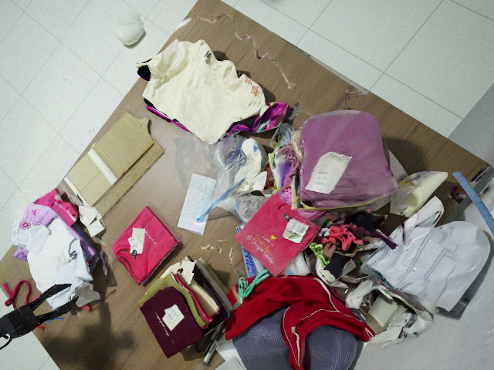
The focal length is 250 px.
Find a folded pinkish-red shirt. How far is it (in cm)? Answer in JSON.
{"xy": [264, 233], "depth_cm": 82.4}
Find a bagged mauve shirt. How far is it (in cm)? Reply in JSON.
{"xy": [355, 137], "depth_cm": 66.1}
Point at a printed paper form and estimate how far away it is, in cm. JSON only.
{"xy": [195, 227], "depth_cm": 92.4}
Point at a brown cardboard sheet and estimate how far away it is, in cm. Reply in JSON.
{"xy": [147, 156], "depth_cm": 99.6}
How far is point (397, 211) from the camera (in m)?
0.720
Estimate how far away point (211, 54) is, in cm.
90.2
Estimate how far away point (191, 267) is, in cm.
78.5
